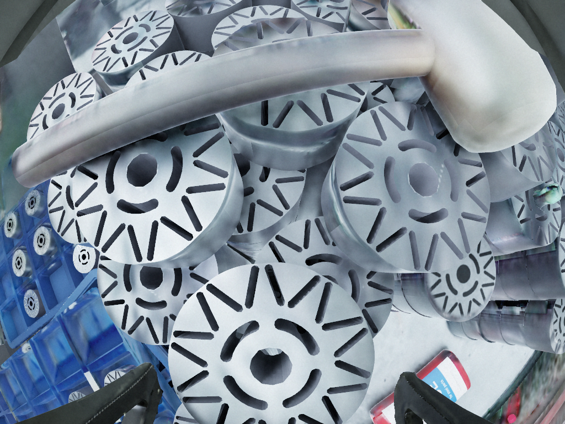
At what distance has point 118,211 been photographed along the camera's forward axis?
9.5 cm

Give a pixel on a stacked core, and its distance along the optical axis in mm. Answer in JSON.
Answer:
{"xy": [516, 290], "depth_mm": 192}

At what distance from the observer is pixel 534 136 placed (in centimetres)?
11.1

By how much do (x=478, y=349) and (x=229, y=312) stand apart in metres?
0.477

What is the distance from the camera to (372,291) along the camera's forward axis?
13.0 cm

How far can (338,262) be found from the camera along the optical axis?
14.6 cm

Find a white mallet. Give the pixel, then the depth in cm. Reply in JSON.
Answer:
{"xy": [449, 63], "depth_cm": 7.4}

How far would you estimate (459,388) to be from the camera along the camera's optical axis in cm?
28.8

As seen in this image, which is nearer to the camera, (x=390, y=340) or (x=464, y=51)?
(x=464, y=51)

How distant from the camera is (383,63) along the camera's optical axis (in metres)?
0.081

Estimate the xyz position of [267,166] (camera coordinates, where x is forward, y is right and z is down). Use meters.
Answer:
(0.141, -0.008, -0.024)

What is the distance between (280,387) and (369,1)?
0.204 meters

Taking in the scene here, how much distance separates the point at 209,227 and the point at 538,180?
170 mm

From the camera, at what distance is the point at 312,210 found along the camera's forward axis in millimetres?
282

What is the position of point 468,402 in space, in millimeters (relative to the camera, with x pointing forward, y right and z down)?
(318, 324, 333)

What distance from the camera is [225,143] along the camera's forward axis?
10.2 cm

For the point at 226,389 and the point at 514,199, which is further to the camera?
the point at 514,199

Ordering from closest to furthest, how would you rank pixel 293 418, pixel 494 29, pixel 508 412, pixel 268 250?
pixel 494 29, pixel 293 418, pixel 268 250, pixel 508 412

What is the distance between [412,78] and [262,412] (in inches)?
7.58

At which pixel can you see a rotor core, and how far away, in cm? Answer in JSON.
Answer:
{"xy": [281, 387], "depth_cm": 8.2}
